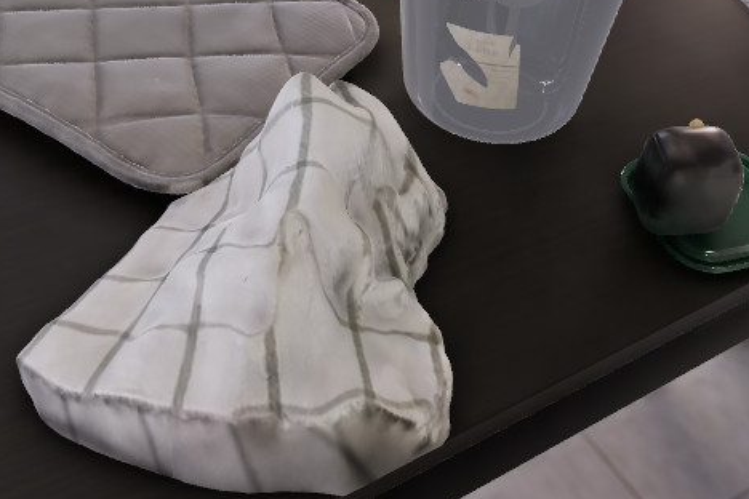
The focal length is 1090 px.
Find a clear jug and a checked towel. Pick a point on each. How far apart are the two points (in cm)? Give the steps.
Clear jug: at (517, 64), depth ≈ 57.1 cm
Checked towel: at (216, 335), depth ≈ 44.1 cm
Gap in the image plane ≈ 17.5 cm
Depth gap = 57.1 − 44.1 = 13.0 cm
Total distance = √(gap in the image plane² + depth gap²) = √(17.5² + 13.0²) = 21.8 cm
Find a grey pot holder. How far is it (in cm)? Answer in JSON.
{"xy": [90, 23], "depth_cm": 63.7}
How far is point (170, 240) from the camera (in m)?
0.52
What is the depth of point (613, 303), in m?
0.54
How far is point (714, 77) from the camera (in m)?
0.71
